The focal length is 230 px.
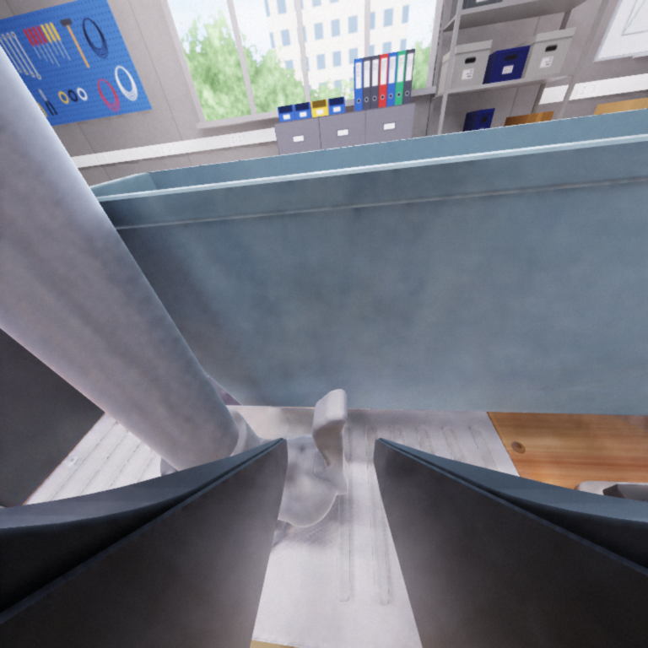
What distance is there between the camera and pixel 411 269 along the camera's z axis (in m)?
0.062

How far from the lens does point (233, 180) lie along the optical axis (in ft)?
0.283

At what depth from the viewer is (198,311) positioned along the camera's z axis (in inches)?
3.20

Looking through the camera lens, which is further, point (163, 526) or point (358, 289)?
point (358, 289)

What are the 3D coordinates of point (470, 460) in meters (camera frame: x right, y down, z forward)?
(0.094, 0.087, 0.146)

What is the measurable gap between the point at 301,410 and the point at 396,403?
9.0cm

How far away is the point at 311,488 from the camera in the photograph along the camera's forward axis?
9.5cm

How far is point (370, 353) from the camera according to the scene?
92 mm

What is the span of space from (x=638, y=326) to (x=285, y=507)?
13.9 centimetres

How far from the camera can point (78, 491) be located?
155mm

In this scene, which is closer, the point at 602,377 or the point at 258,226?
the point at 258,226

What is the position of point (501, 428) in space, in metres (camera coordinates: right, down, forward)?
(0.124, 0.073, 0.159)

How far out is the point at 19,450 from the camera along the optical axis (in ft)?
0.498

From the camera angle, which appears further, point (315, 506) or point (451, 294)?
point (315, 506)

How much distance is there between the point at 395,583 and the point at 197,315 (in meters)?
0.153

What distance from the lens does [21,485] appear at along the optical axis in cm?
15.2

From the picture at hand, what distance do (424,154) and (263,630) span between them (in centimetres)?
20.6

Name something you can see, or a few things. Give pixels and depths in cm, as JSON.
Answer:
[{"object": "tap lever", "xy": [310, 473], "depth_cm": 9.7}]
